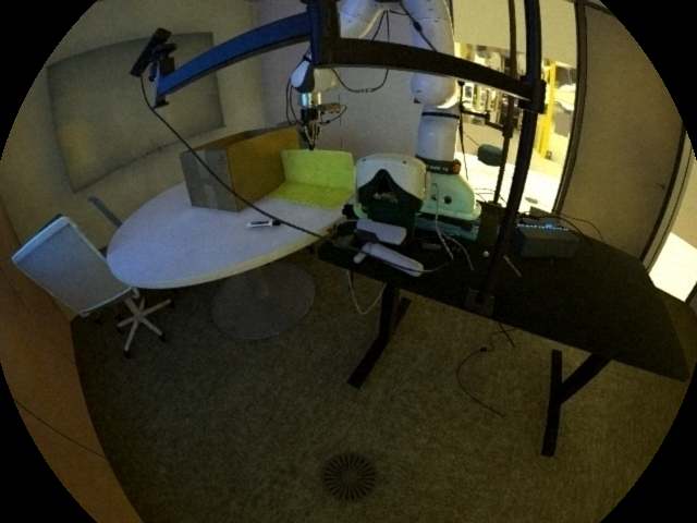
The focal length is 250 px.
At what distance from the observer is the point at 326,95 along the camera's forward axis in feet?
7.656

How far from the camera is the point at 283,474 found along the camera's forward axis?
71.4cm

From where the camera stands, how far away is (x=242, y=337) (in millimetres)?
1279

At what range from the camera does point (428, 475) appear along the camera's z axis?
2.257ft

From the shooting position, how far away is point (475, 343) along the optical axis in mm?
1184

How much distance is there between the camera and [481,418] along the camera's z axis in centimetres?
84.9

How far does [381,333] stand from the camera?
114.0 cm

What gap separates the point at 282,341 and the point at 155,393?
822 millimetres

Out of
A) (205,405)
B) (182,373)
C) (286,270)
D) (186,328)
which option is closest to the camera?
(205,405)

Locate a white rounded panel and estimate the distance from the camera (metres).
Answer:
(411, 182), 0.504 metres

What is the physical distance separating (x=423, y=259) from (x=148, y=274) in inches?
31.72

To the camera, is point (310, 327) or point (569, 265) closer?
point (569, 265)

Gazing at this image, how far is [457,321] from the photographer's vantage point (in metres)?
1.317

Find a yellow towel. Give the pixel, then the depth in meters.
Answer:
[320, 185], 1.022 meters

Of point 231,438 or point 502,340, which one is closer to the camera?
point 231,438

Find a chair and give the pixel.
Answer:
(85,281)

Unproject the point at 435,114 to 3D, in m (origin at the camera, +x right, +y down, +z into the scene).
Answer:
(0.235, -0.397, 0.569)

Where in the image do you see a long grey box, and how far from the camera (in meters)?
[547, 245], 0.543 meters

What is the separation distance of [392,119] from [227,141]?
1699mm

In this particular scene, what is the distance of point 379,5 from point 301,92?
376mm

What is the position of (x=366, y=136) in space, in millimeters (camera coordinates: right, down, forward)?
(190, -1315, 2409)
